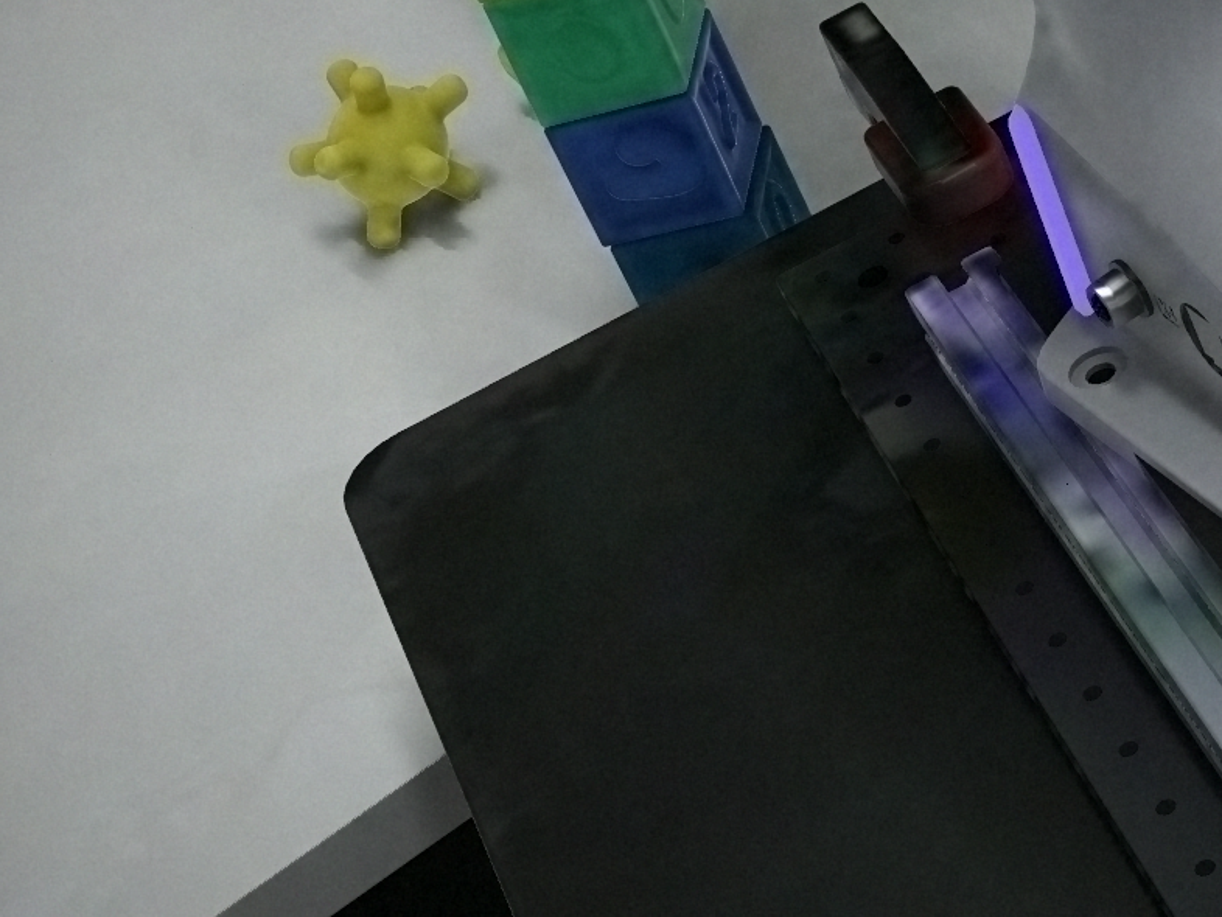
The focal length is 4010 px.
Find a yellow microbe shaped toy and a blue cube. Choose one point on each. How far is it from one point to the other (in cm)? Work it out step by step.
Yellow microbe shaped toy: pixel (381, 143), depth ≈ 153.6 cm
Blue cube: pixel (650, 162), depth ≈ 137.9 cm
Difference across the image ≈ 10.9 cm
Depth difference = 153.6 - 137.9 = 15.7 cm
Distance = √(difference across the image² + depth difference²) = √(10.9² + 15.7²) = 19.1 cm
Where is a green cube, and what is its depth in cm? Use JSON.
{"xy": [628, 41], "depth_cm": 134.9}
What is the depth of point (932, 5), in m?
1.55
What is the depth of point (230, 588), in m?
1.43
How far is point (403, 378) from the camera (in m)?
1.49
